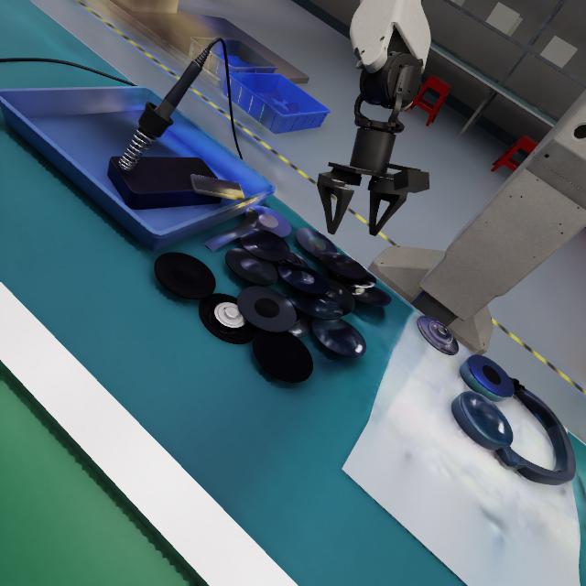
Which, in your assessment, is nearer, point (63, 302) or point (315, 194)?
point (63, 302)

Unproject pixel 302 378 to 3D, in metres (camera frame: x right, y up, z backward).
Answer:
(0.011, -0.099, -0.436)

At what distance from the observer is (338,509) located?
0.367 m

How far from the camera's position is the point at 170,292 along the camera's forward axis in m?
0.459

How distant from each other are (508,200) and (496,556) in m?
0.740

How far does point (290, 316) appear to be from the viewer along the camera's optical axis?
1.585 feet

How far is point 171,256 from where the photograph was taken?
47.9 centimetres

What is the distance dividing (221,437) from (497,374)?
1.437 feet

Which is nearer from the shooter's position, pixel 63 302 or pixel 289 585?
pixel 289 585

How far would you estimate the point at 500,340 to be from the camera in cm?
204.1

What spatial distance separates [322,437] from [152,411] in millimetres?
180

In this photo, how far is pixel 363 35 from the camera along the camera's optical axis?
0.532m

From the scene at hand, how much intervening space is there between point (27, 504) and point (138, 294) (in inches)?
8.78

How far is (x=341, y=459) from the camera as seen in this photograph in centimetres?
40.5

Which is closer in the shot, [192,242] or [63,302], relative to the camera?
[63,302]

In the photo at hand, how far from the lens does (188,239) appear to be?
21.05 inches

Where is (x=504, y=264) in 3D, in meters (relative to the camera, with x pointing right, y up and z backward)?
(0.523, 0.071, -0.938)
